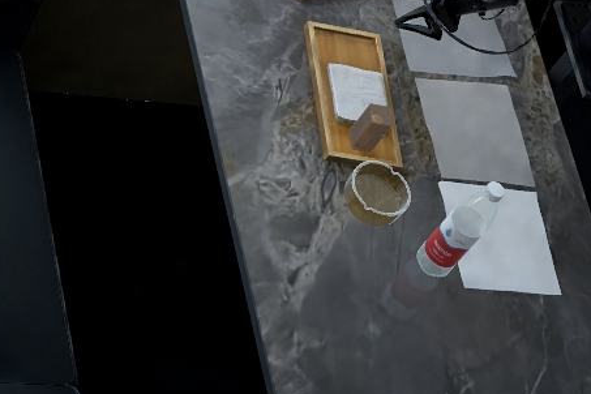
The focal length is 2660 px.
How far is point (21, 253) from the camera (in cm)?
437.2
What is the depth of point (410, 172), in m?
4.47
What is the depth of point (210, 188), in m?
5.20
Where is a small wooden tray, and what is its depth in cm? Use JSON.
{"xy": [334, 47], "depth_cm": 455.2}
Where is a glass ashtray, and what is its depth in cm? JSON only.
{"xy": [363, 196], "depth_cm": 436.8}
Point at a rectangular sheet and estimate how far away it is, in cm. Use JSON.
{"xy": [454, 124], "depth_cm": 458.2}
